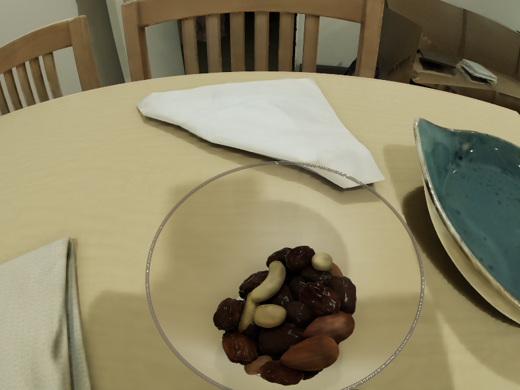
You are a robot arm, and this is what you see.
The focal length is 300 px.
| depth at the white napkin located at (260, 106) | 26 cm. |
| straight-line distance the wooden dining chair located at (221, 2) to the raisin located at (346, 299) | 55 cm. |
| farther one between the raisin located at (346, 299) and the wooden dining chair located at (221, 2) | The wooden dining chair. |
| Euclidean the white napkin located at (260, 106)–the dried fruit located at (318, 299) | 21 cm. |
